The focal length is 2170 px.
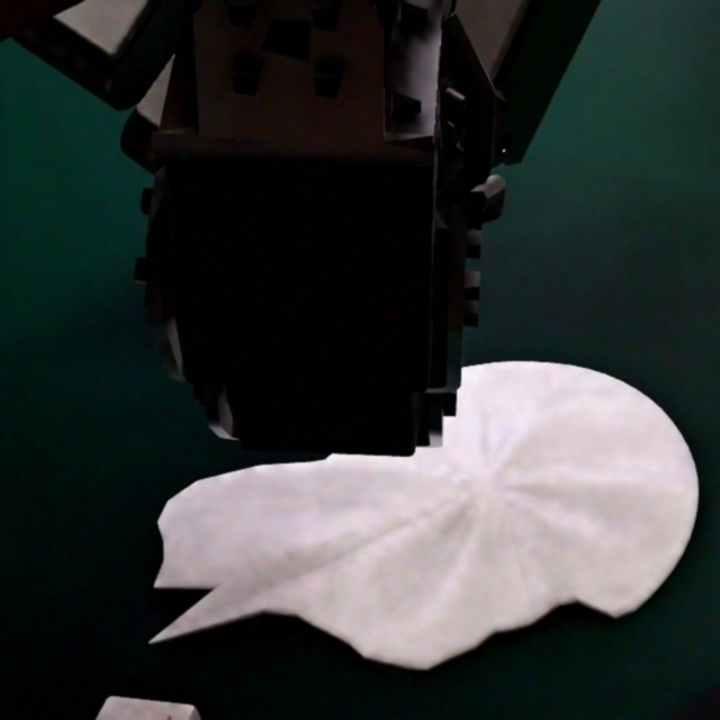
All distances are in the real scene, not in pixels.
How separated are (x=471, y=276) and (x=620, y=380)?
0.505 ft

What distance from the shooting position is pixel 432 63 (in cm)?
27.2

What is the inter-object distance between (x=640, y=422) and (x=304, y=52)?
7.48 inches

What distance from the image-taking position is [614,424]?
422 mm

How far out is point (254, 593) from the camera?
0.41 metres

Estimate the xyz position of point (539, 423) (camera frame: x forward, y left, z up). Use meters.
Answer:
(0.423, -0.035, -0.012)

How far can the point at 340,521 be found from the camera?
0.42 metres

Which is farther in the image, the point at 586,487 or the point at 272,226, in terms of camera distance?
the point at 586,487

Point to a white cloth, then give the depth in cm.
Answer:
(563, 500), 40.8 cm

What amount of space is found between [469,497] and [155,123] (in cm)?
9.9

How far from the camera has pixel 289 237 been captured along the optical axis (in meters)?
0.28

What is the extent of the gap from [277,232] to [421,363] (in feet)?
0.10

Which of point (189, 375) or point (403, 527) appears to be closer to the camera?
point (189, 375)

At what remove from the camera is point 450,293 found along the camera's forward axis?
11.15 inches

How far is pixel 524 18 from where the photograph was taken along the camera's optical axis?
0.40m

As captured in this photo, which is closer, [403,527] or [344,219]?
[344,219]

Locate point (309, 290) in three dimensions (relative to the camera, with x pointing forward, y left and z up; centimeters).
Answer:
(28.1, 0.6, 0.9)

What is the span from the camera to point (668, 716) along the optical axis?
36.4 centimetres
